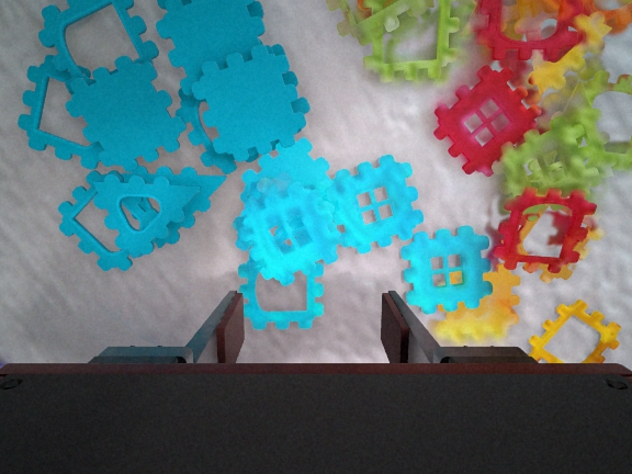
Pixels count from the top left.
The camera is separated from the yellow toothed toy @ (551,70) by 23 cm.
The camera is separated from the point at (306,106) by 23 cm.
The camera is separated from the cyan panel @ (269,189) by 25 cm.
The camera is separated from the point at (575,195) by 24 cm.
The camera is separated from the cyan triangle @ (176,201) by 24 cm.
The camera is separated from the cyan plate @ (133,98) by 23 cm.
